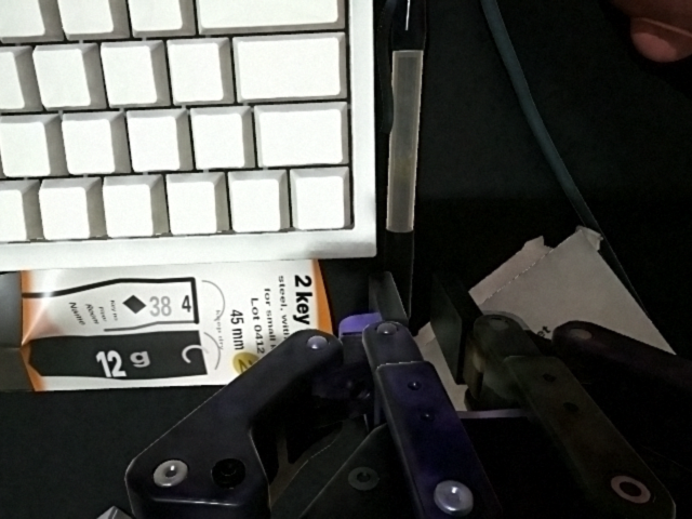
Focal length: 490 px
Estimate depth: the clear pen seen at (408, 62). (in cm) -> About 15.9 cm.
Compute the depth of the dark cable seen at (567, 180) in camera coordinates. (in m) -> About 0.182 m.
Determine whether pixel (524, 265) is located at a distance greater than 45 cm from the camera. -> No.
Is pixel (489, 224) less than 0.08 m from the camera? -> No.
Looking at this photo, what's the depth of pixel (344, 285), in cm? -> About 19.8 cm.
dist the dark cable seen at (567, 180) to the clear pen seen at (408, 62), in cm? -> About 7.3 cm.
